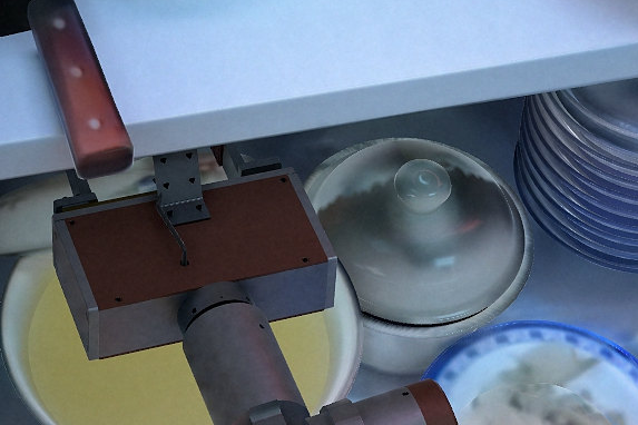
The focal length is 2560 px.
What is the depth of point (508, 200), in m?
1.724
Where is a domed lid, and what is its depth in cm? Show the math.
Pixel: (403, 217)
Opposite edges: (384, 142), (466, 317)
Span in the image = √((466 - 384)² + (317 - 142)²) = 193 px
Real span ≈ 13.4 cm
Distance from the camera = focal length × real span / span in the image = 2560 × 13.4 / 193 = 177.7 cm
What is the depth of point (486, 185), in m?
1.696
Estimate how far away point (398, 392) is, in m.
1.420
